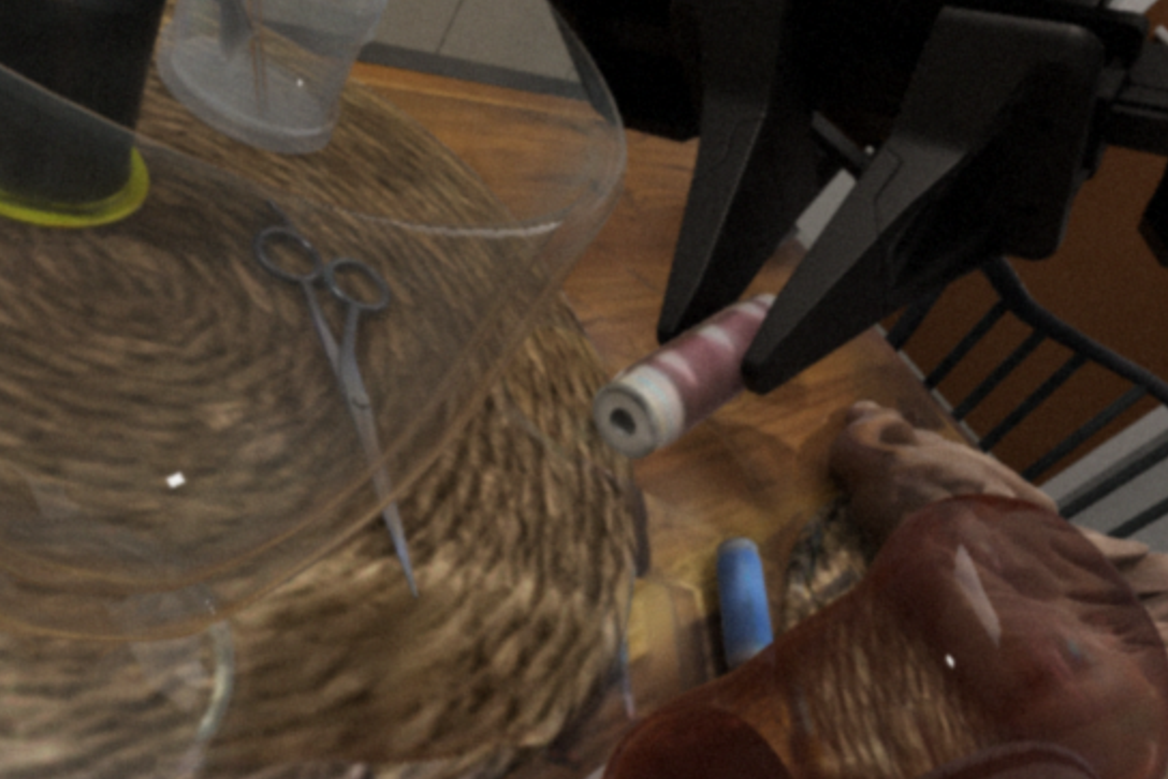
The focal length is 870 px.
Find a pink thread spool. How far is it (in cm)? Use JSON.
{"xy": [666, 400], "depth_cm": 15.8}
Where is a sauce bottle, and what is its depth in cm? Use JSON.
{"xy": [947, 692], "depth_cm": 12.7}
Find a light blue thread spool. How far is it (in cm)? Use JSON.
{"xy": [743, 576], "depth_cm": 31.0}
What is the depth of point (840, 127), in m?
0.476
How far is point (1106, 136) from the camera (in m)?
0.172
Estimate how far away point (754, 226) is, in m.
0.194
